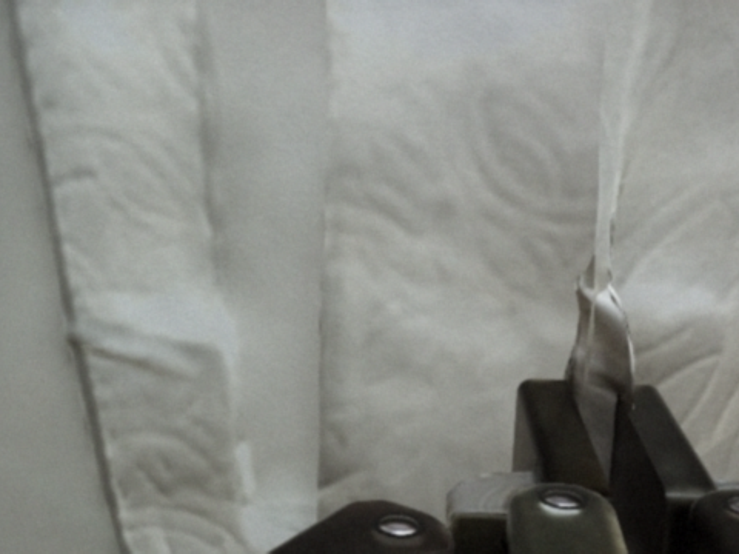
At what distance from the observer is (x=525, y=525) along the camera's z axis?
4.52 inches

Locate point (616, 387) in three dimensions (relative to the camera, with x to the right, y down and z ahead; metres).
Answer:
(0.035, 0.016, 0.157)

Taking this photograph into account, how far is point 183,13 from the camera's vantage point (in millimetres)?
261

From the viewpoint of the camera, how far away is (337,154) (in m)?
0.265

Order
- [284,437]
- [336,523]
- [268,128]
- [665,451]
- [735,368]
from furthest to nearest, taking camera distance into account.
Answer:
[284,437], [268,128], [735,368], [665,451], [336,523]

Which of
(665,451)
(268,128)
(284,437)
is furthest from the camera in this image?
(284,437)

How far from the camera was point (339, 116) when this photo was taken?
26.3 centimetres

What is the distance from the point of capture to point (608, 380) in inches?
6.27

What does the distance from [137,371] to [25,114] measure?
0.071 meters

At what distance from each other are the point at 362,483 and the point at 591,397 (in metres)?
0.132

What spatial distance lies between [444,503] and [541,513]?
0.169m

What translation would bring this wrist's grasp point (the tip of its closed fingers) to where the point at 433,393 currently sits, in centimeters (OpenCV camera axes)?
(-1.5, 0.4, 11.1)

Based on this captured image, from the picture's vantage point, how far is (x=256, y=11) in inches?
10.20

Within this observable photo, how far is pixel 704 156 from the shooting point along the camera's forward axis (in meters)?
0.165

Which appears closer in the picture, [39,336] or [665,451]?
[665,451]

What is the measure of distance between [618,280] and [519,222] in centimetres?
10.1

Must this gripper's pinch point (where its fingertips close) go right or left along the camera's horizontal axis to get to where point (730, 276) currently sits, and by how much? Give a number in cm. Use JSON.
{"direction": "right", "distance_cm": 2.6}

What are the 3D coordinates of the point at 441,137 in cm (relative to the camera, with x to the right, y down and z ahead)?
(1.7, -3.3, 26.2)

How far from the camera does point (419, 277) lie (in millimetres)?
271

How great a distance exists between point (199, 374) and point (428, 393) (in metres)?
0.059

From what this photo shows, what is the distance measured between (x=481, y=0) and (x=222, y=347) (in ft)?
0.351

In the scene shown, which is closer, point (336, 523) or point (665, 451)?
point (336, 523)

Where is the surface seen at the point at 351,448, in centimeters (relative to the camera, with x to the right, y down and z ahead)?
(-0.5, 4.4, 28.3)

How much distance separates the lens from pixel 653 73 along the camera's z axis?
15.4 centimetres

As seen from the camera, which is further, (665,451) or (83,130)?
(83,130)

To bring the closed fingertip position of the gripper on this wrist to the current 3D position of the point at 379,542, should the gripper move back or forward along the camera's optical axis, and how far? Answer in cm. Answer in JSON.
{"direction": "back", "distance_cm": 5.5}

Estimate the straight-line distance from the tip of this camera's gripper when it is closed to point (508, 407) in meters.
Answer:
0.110
